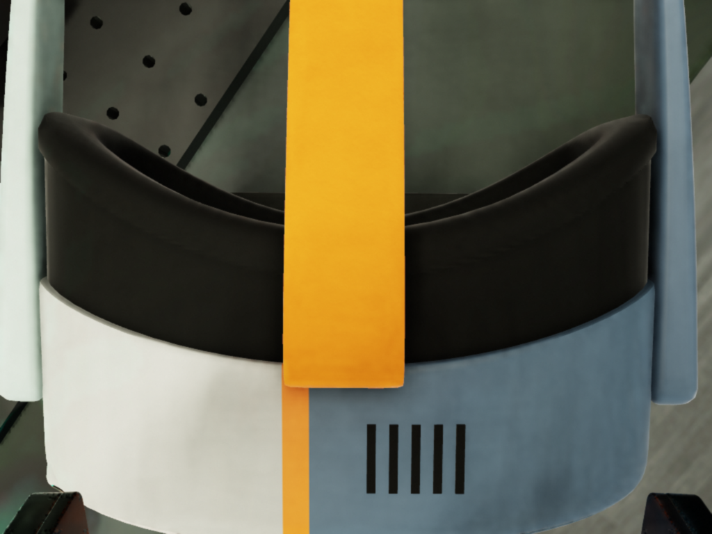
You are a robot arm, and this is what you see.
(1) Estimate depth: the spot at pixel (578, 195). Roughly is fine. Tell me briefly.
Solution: Depth: 0.15 m.
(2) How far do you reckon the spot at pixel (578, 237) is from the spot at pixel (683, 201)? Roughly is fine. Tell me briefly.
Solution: Approximately 0.03 m.
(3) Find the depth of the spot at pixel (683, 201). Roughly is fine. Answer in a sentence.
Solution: It's about 0.16 m away.
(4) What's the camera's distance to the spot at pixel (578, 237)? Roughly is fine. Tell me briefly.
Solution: 0.15 m, roughly.
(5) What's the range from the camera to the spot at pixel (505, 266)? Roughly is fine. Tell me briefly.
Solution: 0.15 m from the camera.
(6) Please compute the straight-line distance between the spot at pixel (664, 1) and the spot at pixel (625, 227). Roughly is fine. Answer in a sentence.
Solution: The distance is about 0.05 m.
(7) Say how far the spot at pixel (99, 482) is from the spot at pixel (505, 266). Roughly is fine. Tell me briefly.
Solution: Approximately 0.11 m.
